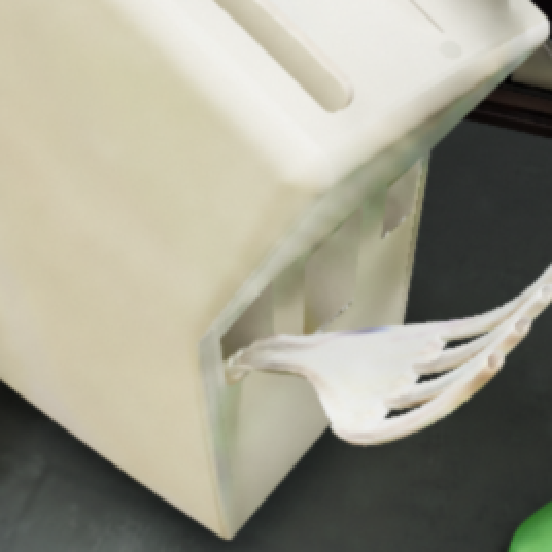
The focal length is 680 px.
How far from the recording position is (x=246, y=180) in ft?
0.24

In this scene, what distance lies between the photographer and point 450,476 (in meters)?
0.16

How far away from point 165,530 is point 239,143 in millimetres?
108

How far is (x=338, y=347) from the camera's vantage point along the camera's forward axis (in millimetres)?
96

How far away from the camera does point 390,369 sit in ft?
0.28

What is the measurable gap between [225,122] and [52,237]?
50 mm

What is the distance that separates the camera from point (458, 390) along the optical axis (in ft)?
0.21

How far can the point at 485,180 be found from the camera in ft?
0.83

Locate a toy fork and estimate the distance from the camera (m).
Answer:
(361, 357), 0.092 m

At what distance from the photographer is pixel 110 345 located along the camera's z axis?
0.12m

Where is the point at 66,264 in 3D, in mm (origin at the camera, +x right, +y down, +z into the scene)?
(-35, -2, 110)

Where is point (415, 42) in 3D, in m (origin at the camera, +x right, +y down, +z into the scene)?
(0.017, -0.031, 0.085)

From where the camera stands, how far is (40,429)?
0.17m
